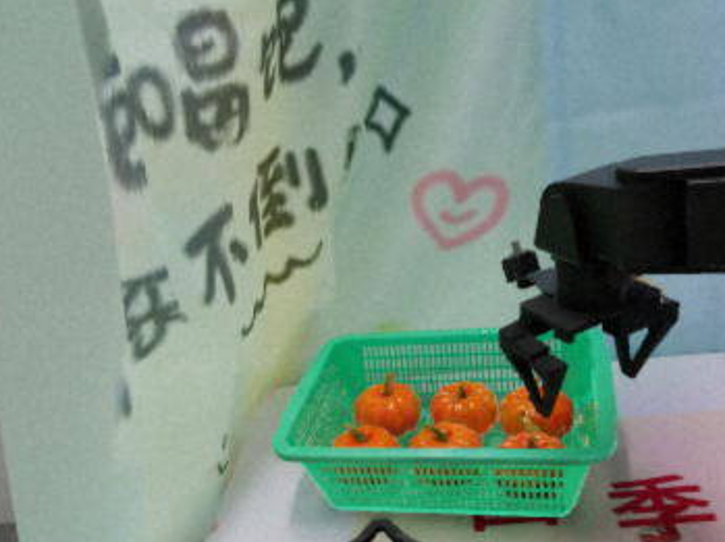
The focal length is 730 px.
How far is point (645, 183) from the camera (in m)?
0.511
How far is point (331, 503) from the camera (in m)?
0.834
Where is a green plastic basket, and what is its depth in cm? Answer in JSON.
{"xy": [582, 356], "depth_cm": 88.2}
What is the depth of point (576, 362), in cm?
89.1
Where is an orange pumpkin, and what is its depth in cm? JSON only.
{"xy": [404, 412], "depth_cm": 90.0}
